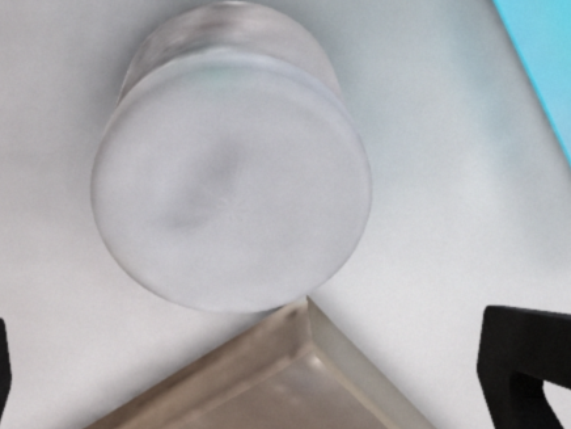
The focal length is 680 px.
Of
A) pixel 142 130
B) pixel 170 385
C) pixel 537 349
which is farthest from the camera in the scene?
pixel 170 385

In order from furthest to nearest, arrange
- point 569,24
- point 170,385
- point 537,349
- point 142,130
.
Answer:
point 170,385, point 569,24, point 142,130, point 537,349

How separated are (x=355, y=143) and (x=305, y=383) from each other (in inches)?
3.95

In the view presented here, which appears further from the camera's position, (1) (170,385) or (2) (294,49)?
(1) (170,385)

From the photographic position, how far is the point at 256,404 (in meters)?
0.217

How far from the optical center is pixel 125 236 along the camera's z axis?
0.147m

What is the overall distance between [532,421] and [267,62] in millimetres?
80

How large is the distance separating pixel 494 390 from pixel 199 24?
101 mm

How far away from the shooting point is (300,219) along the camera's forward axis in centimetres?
14.7

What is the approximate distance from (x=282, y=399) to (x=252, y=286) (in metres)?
0.074

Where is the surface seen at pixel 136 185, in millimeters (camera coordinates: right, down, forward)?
(-31, -6, 140)

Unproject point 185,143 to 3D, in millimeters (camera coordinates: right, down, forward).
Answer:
(-20, -14, 136)

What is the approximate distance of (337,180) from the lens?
0.143m

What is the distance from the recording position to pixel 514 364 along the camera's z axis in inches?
4.48

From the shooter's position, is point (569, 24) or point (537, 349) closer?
point (537, 349)

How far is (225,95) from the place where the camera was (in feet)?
0.431

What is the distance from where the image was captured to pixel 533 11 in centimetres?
18.0

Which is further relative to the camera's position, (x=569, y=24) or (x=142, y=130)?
(x=569, y=24)

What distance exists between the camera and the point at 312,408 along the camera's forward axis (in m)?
0.219

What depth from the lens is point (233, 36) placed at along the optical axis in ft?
0.486

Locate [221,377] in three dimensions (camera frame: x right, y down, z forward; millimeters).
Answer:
(-21, 53, 221)

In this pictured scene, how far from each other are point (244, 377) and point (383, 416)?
0.049 meters

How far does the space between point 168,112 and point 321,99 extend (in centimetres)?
3.0
